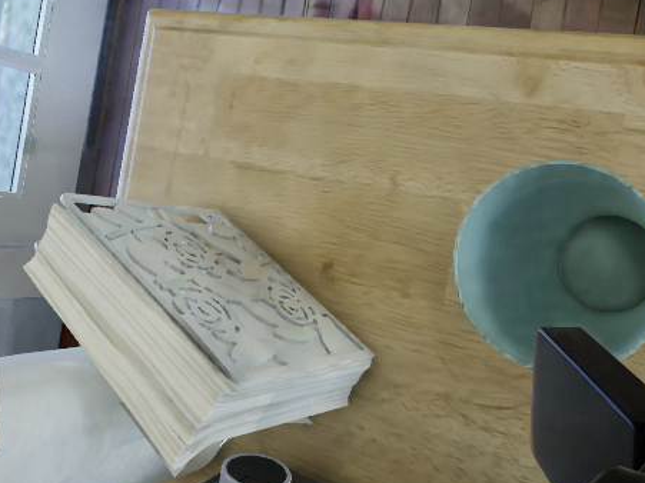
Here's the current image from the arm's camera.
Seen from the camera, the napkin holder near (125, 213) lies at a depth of 18.5 inches.
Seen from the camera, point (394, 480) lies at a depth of 20.0 inches.
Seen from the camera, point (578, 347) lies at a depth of 4.5 inches.
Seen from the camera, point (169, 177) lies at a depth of 23.6 inches.
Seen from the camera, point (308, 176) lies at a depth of 21.3 inches.
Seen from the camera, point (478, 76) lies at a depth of 19.1 inches.
